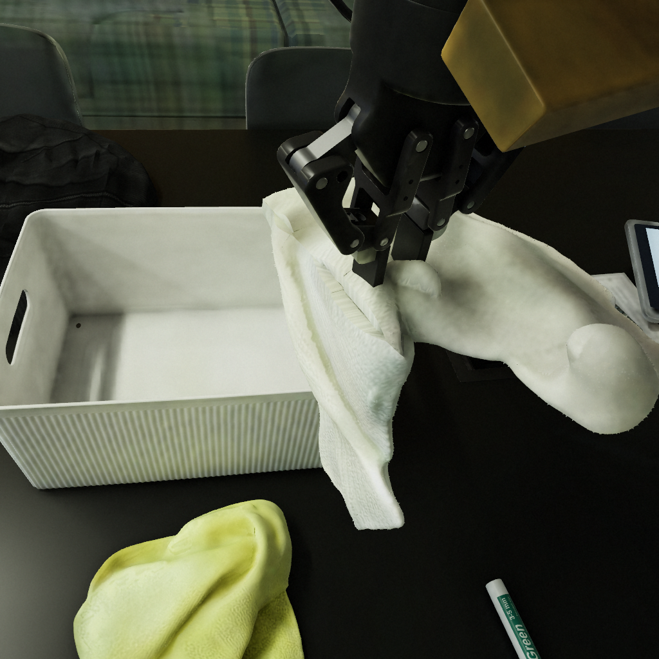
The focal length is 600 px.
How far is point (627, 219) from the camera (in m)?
1.12
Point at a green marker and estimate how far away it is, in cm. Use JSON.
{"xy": [512, 621], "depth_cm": 57.0}
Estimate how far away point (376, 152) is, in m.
0.25
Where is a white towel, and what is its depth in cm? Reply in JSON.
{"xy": [354, 338], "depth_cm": 32.7}
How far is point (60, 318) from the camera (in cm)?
76.9
